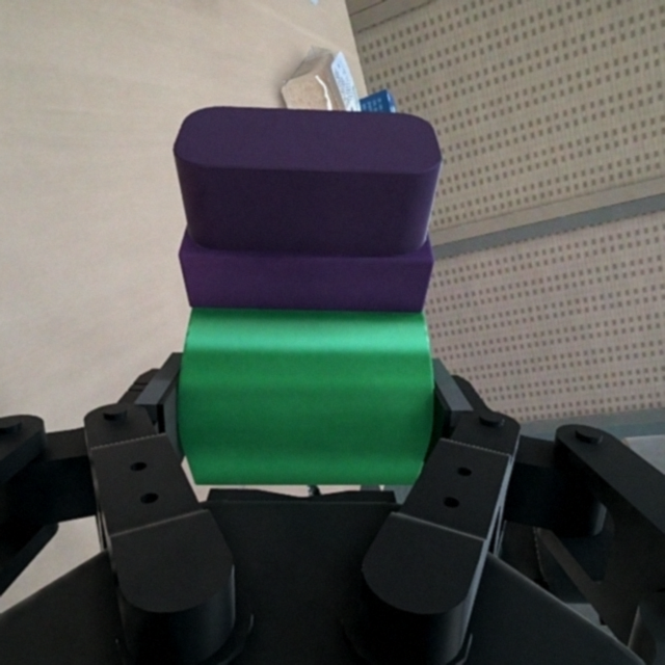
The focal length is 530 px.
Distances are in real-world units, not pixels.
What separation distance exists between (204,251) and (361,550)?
0.263 feet

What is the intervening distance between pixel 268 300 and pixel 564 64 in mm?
1171

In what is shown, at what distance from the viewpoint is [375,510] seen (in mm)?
83

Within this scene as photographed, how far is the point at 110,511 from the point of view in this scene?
0.071 meters

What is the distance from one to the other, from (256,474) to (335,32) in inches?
30.23

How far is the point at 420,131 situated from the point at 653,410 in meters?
1.342

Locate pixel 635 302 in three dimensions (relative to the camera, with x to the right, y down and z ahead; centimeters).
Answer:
(67.2, -6.6, 117.4)

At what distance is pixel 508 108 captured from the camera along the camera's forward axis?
111.9 cm

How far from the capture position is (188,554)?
0.198 ft

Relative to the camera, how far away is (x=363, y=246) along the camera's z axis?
0.416 ft

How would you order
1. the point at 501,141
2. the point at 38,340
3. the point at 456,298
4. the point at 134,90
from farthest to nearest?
the point at 456,298 → the point at 501,141 → the point at 134,90 → the point at 38,340

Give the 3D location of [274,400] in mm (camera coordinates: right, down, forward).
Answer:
(-14, 16, 127)

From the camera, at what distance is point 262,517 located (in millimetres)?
80

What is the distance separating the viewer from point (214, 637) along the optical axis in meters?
0.056

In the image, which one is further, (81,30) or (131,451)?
(81,30)

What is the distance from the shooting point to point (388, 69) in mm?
1161

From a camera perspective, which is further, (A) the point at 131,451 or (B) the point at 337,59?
(B) the point at 337,59
